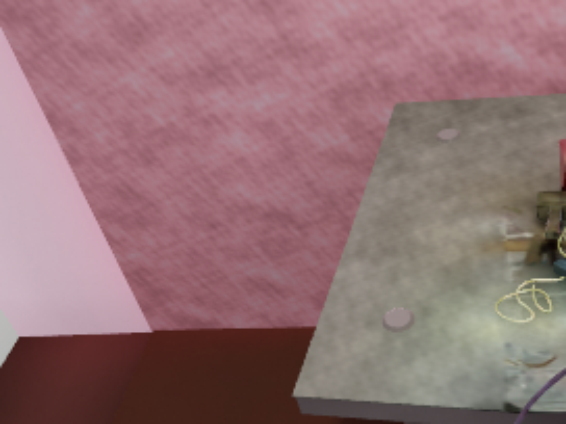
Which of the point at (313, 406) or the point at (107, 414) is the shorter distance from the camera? The point at (313, 406) sits closer.
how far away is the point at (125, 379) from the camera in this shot Estimated at 7.5 ft.
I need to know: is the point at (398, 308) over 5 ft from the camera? No.
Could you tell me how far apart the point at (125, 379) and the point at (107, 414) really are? approx 0.4 ft
